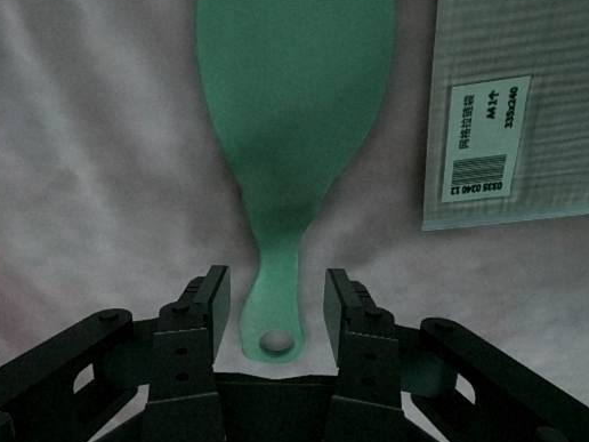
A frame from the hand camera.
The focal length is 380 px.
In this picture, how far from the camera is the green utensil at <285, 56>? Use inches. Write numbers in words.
Five inches.
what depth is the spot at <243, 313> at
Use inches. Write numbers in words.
Seven inches.
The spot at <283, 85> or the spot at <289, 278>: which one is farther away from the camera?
The spot at <289, 278>.
